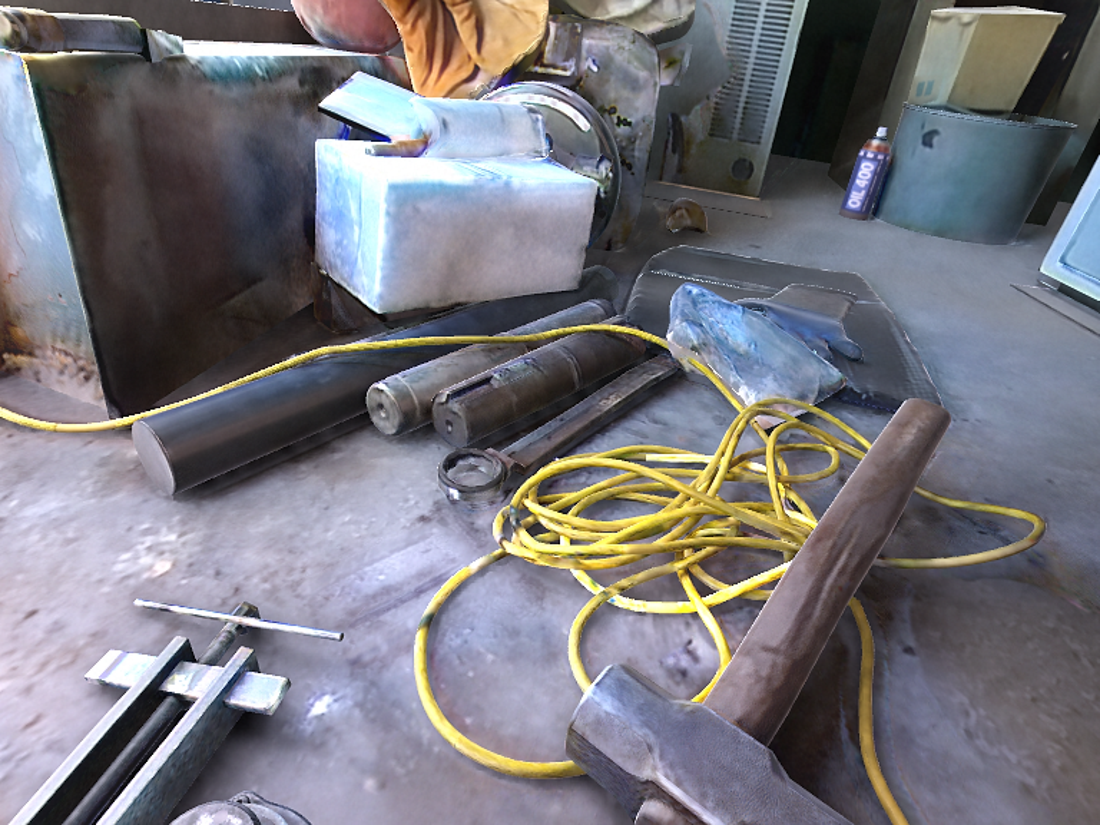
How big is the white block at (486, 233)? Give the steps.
Physical span ~ 26.6 cm
Endpoints: (315, 223), (588, 239)
Span in the image = sqrt((588 - 315)**2 + (239 - 223)**2) = 273 px
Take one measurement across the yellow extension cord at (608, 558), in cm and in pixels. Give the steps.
Physical span ~ 15.2 cm
Endpoints: (514, 495), (724, 636)
Span in the image = sqrt((724 - 514)**2 + (636 - 495)**2) = 253 px
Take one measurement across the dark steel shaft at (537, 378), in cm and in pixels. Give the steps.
Physical span ~ 4.6 cm
Endpoints: (525, 353), (549, 403)
Span in the image = sqrt((549 - 525)**2 + (403 - 353)**2) = 55 px
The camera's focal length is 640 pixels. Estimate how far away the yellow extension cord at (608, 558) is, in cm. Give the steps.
Distance from the camera = focal length * physical span / span in the image = 640 * 15.2 / 253 = 38.5 cm
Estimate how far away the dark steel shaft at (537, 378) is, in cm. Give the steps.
Distance from the camera = focal length * physical span / span in the image = 640 * 4.6 / 55 = 53.5 cm
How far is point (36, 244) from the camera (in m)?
0.426
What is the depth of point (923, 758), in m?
0.305
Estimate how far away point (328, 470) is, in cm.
44.6
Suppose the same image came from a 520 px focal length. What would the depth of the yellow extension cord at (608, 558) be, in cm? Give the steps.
Distance from the camera = focal length * physical span / span in the image = 520 * 15.2 / 253 = 31.2 cm
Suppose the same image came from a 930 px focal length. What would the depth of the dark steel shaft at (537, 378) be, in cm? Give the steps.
Distance from the camera = focal length * physical span / span in the image = 930 * 4.6 / 55 = 77.8 cm
